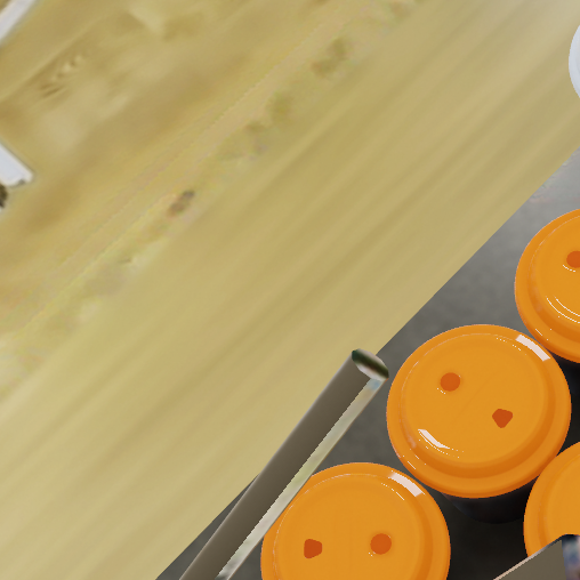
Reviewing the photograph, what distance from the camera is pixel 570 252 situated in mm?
606

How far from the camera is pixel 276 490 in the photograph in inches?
15.58

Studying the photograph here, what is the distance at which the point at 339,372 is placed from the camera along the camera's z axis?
0.378m

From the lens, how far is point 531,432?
564 mm

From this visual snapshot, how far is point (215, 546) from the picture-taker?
0.413 meters

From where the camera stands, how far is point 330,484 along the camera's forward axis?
578 mm

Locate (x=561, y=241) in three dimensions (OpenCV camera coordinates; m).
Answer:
(0.136, -0.025, 0.610)

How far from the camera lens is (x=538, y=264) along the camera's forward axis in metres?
0.606

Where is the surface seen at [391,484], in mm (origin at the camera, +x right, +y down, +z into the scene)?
(47, 91, 571)

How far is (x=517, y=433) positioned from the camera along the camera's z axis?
1.858ft

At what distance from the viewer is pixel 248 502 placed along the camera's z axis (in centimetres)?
40.3
